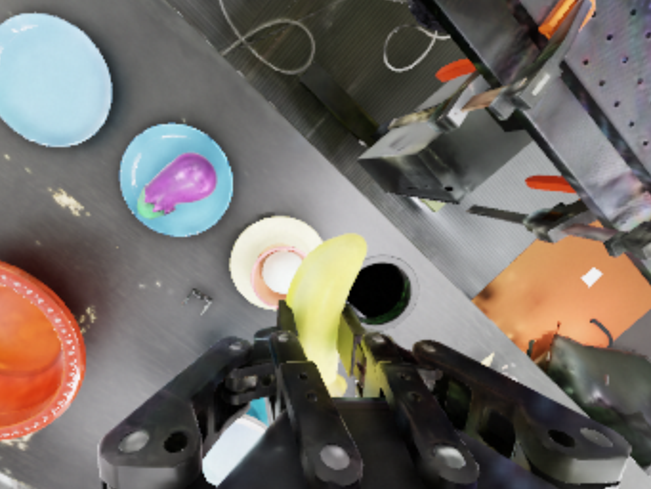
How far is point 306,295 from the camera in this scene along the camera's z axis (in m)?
0.148

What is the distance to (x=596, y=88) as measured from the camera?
1.065ft

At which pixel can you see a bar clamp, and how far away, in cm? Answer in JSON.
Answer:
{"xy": [646, 249], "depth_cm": 33.9}

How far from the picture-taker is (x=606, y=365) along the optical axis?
1390 mm

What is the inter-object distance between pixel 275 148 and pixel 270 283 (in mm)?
126

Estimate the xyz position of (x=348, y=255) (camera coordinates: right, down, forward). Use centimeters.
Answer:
(0.8, 0.5, 15.3)

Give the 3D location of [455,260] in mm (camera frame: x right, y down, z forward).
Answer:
(449, 62, 1252)

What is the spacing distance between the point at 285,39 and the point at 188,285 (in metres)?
0.914

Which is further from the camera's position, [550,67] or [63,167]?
[550,67]

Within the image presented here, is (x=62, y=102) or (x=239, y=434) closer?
(x=62, y=102)

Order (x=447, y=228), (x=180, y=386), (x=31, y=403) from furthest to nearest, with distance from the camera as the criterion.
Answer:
(x=447, y=228) → (x=31, y=403) → (x=180, y=386)

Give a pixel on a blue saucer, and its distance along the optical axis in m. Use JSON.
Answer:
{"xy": [65, 79], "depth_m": 0.227}

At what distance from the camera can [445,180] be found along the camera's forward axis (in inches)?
22.19

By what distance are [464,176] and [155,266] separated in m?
0.503

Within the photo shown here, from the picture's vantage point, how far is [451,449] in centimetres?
7.5

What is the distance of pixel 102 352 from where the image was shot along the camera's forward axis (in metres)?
0.288

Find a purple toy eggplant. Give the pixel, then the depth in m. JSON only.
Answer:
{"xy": [161, 191], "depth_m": 0.237}

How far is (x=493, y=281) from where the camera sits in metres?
1.310

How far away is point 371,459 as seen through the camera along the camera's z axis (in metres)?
0.076

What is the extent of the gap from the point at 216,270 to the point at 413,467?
0.261m
